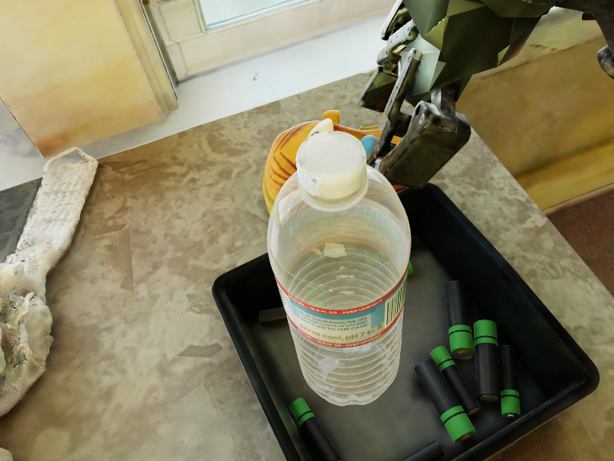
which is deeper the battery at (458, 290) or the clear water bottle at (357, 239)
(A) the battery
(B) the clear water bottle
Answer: A
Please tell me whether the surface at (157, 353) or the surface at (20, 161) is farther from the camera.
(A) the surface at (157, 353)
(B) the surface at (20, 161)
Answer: B
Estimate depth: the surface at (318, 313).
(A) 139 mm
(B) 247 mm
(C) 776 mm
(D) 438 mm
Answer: B
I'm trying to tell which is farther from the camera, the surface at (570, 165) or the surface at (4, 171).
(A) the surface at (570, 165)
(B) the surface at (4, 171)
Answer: A
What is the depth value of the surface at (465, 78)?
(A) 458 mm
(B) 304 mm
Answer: B
